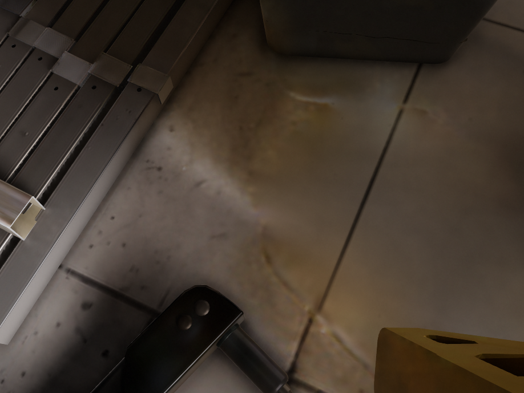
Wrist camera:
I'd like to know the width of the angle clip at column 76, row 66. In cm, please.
2.6 cm

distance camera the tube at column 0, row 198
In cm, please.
31.4 cm

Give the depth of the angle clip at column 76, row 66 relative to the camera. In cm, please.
37.0 cm

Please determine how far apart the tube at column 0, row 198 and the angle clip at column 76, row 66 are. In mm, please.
115 mm

